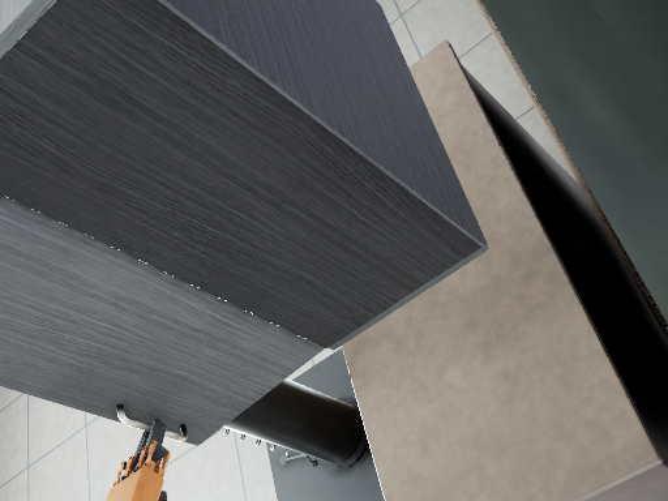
depth to point (529,278) (m): 1.58
point (531,196) depth (m): 1.78
point (406,84) camera range (m): 1.38
distance from point (529,278) to point (502,244) (m): 0.10
